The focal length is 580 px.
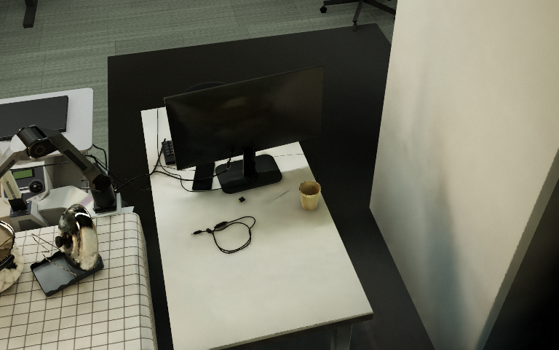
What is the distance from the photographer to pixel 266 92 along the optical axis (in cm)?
194.9

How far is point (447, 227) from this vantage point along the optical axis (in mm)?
2137

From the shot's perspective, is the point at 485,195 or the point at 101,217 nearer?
the point at 485,195

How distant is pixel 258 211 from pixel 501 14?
0.997 metres

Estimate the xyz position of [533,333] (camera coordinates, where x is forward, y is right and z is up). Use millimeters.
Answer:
(2010, 887, -552)

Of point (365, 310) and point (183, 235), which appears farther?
point (183, 235)

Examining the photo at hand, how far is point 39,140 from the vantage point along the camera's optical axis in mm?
1675

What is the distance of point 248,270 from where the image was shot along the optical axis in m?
1.847

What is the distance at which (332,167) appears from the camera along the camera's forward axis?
329.2cm

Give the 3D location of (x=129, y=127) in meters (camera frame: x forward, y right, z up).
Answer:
(3.577, -0.928, 0.291)

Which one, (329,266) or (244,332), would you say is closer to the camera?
(244,332)

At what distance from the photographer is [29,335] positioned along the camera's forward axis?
5.529 ft

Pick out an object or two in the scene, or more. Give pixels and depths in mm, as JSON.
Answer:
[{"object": "black rack", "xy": [52, 278], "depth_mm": 1831}, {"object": "coiled black cable", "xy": [218, 226], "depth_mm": 1971}, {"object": "silver pot lid", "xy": [78, 222], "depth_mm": 1753}, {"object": "monitor", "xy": [205, 137], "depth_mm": 1984}]

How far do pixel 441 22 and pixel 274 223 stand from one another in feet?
2.876

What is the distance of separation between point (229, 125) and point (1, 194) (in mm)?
961

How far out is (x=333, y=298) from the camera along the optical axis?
176.7cm

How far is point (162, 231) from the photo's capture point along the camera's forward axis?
77.67 inches

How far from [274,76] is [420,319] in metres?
1.321
